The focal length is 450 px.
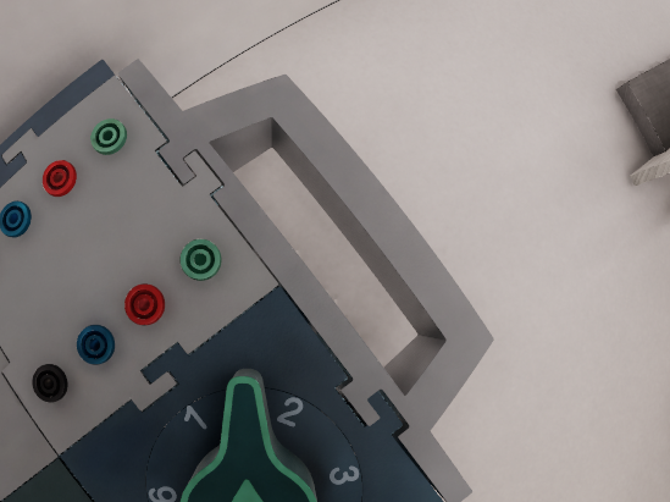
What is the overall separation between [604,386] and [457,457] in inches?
4.45

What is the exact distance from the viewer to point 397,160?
0.24 m

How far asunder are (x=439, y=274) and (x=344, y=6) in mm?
195

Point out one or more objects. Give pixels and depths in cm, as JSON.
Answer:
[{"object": "control box", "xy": [118, 393], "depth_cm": 13.0}]

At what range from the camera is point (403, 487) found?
13.9cm

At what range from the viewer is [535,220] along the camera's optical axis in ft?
0.83

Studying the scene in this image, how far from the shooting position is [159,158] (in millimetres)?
143

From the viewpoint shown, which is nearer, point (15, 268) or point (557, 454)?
point (15, 268)

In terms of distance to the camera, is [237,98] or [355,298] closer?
[237,98]

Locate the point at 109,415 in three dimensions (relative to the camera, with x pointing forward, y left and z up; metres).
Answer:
(0.130, 0.075, -0.055)

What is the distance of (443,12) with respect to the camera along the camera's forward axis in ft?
0.88

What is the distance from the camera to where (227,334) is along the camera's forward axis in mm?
138

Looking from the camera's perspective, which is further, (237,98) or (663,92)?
(663,92)

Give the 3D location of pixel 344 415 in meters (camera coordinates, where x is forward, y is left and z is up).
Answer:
(0.139, -0.004, -0.053)

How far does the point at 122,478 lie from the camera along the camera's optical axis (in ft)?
0.41

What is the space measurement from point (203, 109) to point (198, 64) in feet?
0.31

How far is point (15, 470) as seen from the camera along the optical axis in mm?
120

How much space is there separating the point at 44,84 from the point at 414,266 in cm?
16.2
